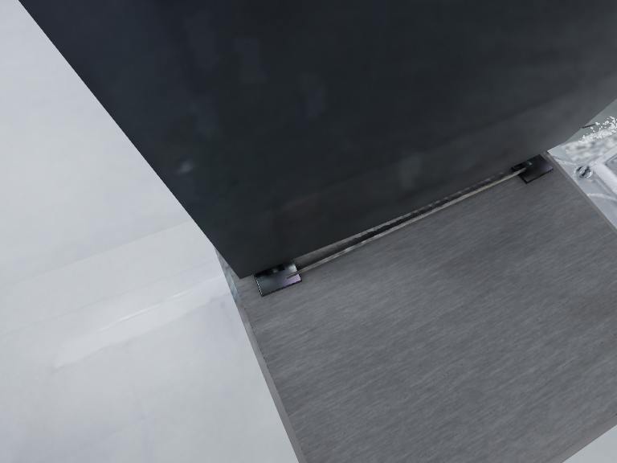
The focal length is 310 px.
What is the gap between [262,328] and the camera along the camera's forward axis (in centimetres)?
54.3

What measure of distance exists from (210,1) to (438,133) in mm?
305

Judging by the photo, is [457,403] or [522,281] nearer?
[457,403]

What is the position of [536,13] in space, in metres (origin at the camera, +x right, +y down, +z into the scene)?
(0.192, -0.184, 0.262)

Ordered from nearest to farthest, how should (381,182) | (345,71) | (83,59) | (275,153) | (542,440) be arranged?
(83,59) < (345,71) < (275,153) < (381,182) < (542,440)

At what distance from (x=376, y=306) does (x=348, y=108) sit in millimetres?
390

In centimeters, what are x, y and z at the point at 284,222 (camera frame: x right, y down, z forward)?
(-3.2, -1.3, 42.3)

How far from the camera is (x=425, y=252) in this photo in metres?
0.602

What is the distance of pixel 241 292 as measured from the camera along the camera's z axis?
1.862 ft

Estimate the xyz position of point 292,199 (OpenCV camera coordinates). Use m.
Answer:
(-0.019, -0.038, 0.374)

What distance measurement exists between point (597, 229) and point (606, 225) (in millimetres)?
23

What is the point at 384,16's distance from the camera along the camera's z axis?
7.95 inches

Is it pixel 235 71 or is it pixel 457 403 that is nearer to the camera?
pixel 235 71

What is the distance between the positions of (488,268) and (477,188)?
17.8cm

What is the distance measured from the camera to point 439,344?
0.536m

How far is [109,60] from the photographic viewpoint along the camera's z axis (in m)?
0.159

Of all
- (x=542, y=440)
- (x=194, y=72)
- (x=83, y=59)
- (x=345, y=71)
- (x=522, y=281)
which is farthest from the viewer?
(x=522, y=281)

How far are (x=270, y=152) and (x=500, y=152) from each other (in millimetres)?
460

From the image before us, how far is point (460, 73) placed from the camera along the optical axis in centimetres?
29.0

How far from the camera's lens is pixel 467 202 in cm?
64.8

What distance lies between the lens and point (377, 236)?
599mm

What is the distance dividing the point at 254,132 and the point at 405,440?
1.649 ft

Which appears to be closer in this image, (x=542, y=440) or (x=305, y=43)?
(x=305, y=43)
